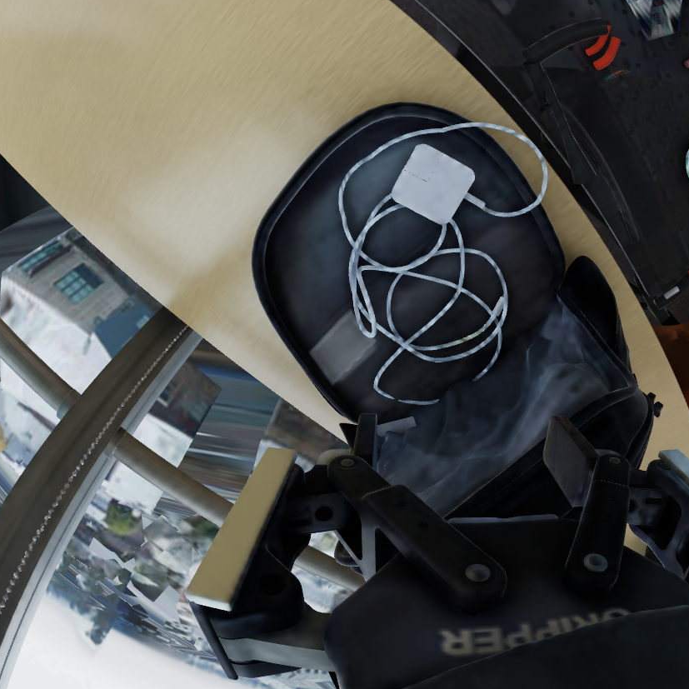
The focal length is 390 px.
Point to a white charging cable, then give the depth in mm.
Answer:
[356,247], 341 mm

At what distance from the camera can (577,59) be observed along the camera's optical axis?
0.804ft

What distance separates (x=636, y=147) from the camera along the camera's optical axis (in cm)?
27.4

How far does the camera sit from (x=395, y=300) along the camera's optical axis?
0.366 meters

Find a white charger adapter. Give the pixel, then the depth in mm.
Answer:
(423, 174), 295 mm

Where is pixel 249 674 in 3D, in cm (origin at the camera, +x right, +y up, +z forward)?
(-2.4, -7.2, 6.4)

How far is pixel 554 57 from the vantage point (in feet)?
0.823

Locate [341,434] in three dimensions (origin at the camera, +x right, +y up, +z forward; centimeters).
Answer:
(-0.6, -13.7, 59.0)

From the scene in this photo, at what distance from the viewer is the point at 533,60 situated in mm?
245

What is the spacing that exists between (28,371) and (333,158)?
43.9 centimetres

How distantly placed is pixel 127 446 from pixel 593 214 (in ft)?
2.499

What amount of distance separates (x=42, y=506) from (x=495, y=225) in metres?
0.525

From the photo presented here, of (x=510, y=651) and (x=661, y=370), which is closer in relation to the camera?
(x=510, y=651)

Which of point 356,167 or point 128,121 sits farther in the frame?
point 128,121

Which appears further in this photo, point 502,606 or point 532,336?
point 532,336

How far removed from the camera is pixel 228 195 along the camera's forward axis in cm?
40.5

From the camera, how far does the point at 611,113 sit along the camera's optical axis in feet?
0.865

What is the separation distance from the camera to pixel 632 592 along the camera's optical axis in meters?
0.054

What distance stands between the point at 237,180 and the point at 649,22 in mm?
440
